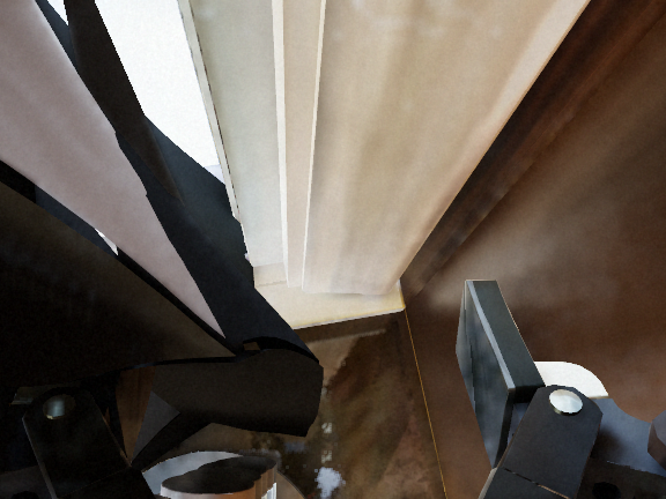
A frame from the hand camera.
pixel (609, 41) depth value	218 mm
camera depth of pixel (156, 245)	84 mm
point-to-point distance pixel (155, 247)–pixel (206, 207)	395 mm
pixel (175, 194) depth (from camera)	227 mm
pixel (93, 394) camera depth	128 mm
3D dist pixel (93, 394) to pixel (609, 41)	178 mm
